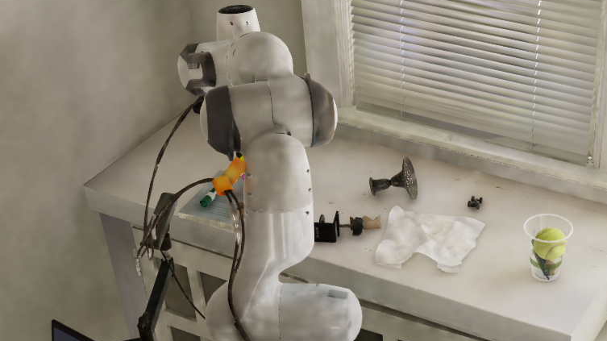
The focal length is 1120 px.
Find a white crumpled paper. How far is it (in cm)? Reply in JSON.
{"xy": [435, 240], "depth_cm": 228.7}
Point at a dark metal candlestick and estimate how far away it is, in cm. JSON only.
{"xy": [401, 183], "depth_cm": 240.2}
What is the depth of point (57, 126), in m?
2.377
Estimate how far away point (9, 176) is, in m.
2.290
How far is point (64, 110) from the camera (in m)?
2.383
